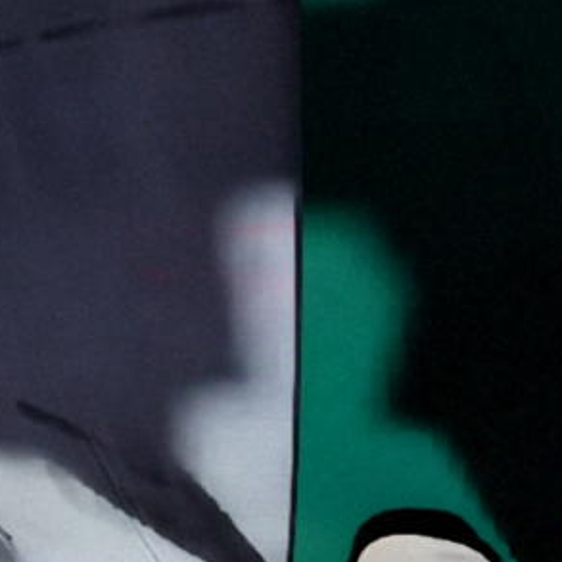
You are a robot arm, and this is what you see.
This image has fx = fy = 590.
nearer item, pixel (100, 419) vs pixel (305, 231)	Pixel (305, 231).
which farther pixel (50, 522) or pixel (275, 401)	Pixel (50, 522).
pixel (198, 33) distance from viewpoint	65mm.
